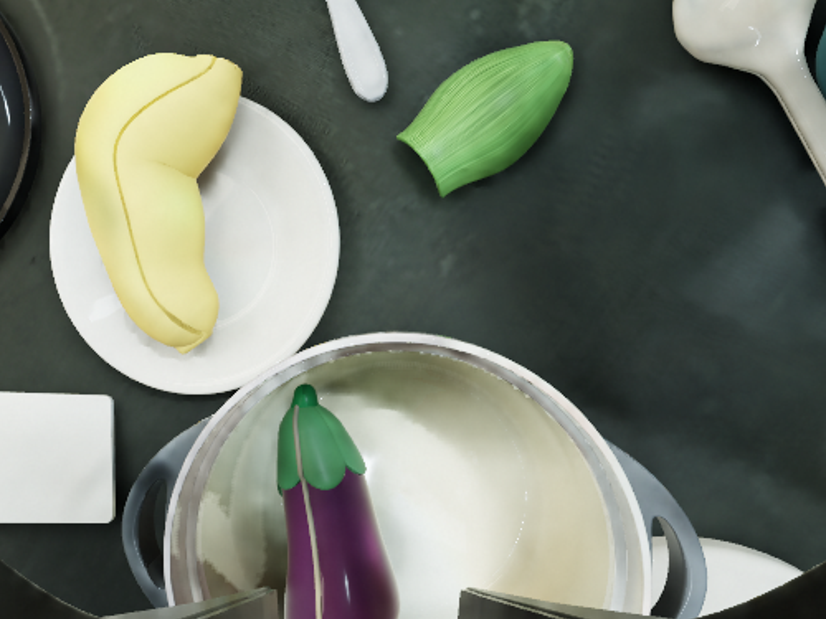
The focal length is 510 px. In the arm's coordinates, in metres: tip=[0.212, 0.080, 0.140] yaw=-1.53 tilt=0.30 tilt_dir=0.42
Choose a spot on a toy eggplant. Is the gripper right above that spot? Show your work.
Toy eggplant: pixel (360, 604)
Where the gripper would land: (385, 491)
Offset right in the image ~ -0.005 m
Offset up in the image ~ -0.019 m
Image right, in the arm's axes = (cos(yaw), sin(yaw)) = (cos(-1.53), sin(-1.53)) = (0.041, -0.999)
Image up, in the arm's axes = (-sin(yaw), cos(yaw)) = (0.999, 0.041)
Move = offset right * image right + offset up * image up = -0.005 * (0.041, -0.999) + (-0.019) * (0.999, 0.041) = (-0.019, 0.004) m
Target = tip + move = (0.212, 0.080) + (-0.019, 0.004) = (0.193, 0.084) m
Distance to move = sqrt((-0.019)**2 + 0.004**2) = 0.019 m
Lined up (within 0.02 m)? 0.019 < 0.02, so yes
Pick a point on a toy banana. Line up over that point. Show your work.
Toy banana: pixel (139, 220)
Where the gripper would land: (385, 491)
Offset right in the image ~ -0.068 m
Offset up in the image ~ 0.090 m
Image right, in the arm's axes = (cos(yaw), sin(yaw)) = (cos(-1.53), sin(-1.53)) = (0.041, -0.999)
Image up, in the arm's axes = (-sin(yaw), cos(yaw)) = (0.999, 0.041)
Move = offset right * image right + offset up * image up = -0.068 * (0.041, -0.999) + 0.090 * (0.999, 0.041) = (0.087, 0.072) m
Target = tip + move = (0.212, 0.080) + (0.087, 0.072) = (0.299, 0.152) m
Distance to move = sqrt(0.087**2 + 0.072**2) = 0.113 m
Lined up before moving (within 0.02 m)? 0.113 >= 0.02, so no
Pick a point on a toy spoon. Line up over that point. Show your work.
Toy spoon: pixel (754, 18)
Where the gripper would land: (385, 491)
Offset right in the image ~ 0.105 m
Offset up in the image ~ 0.146 m
Image right, in the arm's axes = (cos(yaw), sin(yaw)) = (cos(-1.53), sin(-1.53)) = (0.041, -0.999)
Image up, in the arm's axes = (-sin(yaw), cos(yaw)) = (0.999, 0.041)
Move = offset right * image right + offset up * image up = 0.105 * (0.041, -0.999) + 0.146 * (0.999, 0.041) = (0.150, -0.099) m
Target = tip + move = (0.212, 0.080) + (0.150, -0.099) = (0.362, -0.019) m
Distance to move = sqrt(0.150**2 + (-0.099)**2) = 0.180 m
Lined up before moving (within 0.02 m)? 0.180 >= 0.02, so no
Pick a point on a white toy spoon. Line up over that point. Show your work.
White toy spoon: pixel (351, 22)
Where the gripper would land: (385, 491)
Offset right in the image ~ -0.012 m
Offset up in the image ~ 0.158 m
Image right, in the arm's axes = (cos(yaw), sin(yaw)) = (cos(-1.53), sin(-1.53)) = (0.041, -0.999)
Image up, in the arm's axes = (-sin(yaw), cos(yaw)) = (0.999, 0.041)
Move = offset right * image right + offset up * image up = -0.012 * (0.041, -0.999) + 0.158 * (0.999, 0.041) = (0.157, 0.018) m
Target = tip + move = (0.212, 0.080) + (0.157, 0.018) = (0.369, 0.098) m
Distance to move = sqrt(0.157**2 + 0.018**2) = 0.158 m
Lined up before moving (within 0.02 m)? 0.158 >= 0.02, so no
